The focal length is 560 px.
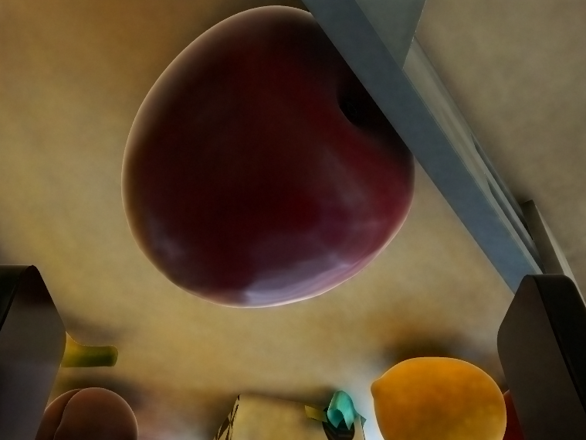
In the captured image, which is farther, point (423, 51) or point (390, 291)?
point (390, 291)

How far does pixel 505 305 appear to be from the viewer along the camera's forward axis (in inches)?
10.11

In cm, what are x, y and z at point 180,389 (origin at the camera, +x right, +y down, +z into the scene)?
(-6.4, 9.6, 31.6)

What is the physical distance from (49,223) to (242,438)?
15.3cm

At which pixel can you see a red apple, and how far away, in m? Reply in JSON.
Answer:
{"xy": [215, 184], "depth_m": 0.121}

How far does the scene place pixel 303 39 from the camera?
0.13 m

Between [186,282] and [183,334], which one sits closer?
[186,282]

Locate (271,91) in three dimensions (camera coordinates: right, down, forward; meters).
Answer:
(-0.005, -0.027, 0.118)

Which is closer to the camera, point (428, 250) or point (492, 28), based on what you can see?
point (492, 28)

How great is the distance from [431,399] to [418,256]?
6.5cm

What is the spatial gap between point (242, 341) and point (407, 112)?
18.6 cm

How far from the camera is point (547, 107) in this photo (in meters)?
0.18

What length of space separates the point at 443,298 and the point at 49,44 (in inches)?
7.40

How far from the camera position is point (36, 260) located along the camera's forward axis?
0.804 ft

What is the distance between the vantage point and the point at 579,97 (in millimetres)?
176

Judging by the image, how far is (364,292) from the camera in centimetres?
25.3

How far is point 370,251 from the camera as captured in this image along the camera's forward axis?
136mm

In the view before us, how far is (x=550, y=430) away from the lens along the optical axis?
84mm
